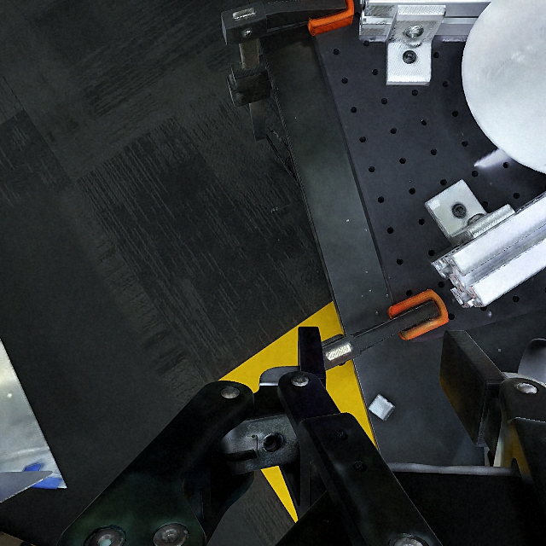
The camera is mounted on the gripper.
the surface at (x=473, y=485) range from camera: 3.5 in
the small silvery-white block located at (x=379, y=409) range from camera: 14.0 in
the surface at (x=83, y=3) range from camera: 47.9 in
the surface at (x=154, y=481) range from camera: 3.4 in
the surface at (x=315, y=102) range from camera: 15.2 in
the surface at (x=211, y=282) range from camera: 44.1 in
